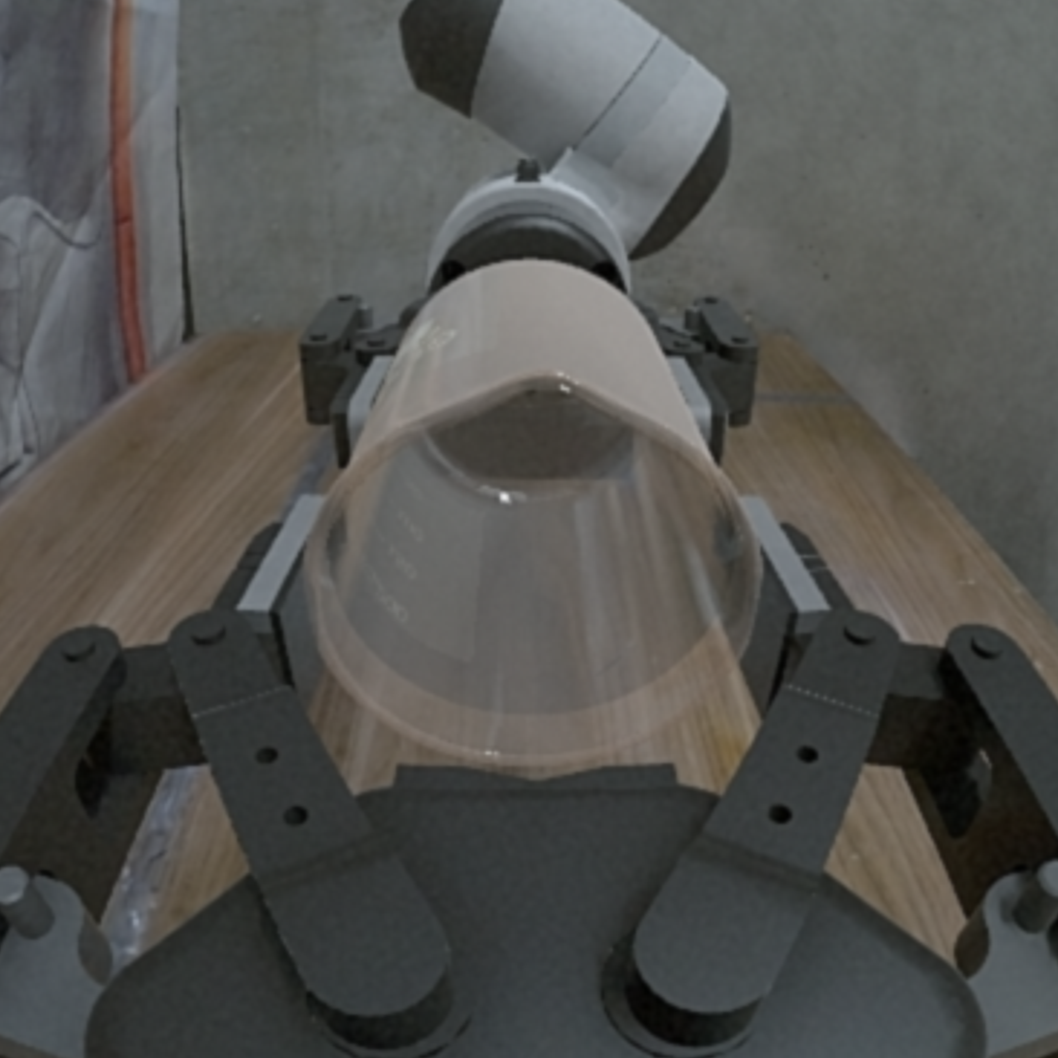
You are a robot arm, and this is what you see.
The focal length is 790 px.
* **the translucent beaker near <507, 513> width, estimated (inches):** 2.7
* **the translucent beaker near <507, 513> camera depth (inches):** 8.3
